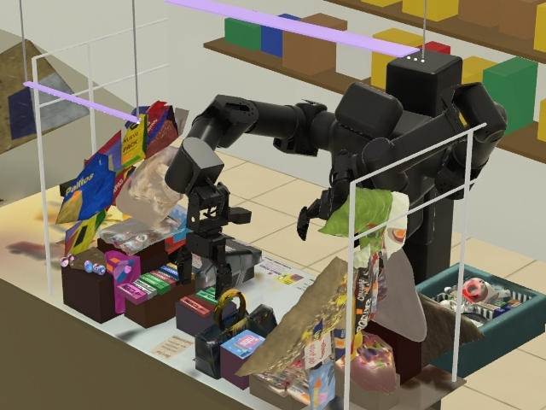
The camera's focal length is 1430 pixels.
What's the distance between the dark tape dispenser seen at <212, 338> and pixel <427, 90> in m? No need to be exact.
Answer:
~0.9 meters
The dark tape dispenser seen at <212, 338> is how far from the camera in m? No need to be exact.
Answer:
~3.2 meters
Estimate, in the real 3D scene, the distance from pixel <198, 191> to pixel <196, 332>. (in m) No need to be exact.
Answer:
~0.3 meters
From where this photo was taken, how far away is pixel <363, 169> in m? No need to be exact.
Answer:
~3.3 meters
